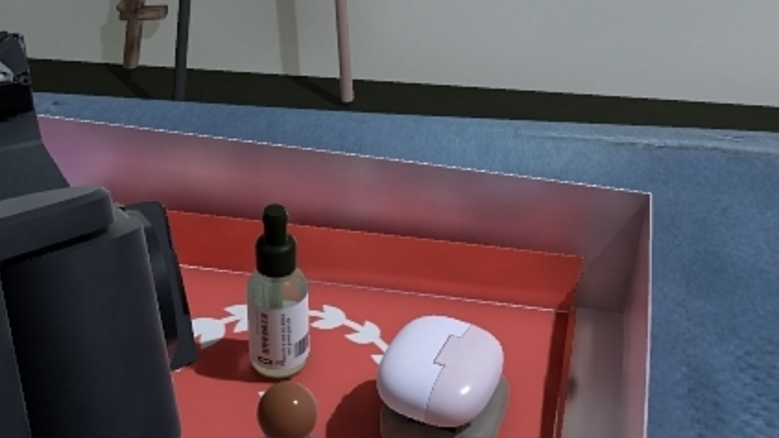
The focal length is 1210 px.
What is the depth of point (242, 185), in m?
0.611
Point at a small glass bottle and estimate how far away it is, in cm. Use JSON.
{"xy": [272, 300], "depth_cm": 52.5}
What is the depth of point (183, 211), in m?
0.623
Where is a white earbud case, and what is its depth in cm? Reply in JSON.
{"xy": [458, 374], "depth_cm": 49.0}
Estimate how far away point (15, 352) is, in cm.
29.0
